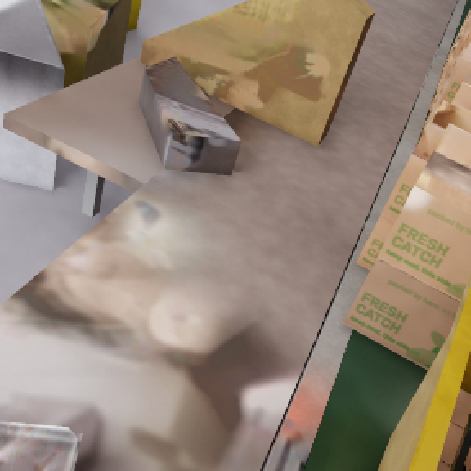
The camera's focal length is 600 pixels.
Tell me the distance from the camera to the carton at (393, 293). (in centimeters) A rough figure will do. about 85 centimetres
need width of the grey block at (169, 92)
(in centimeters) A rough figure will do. about 15 centimetres
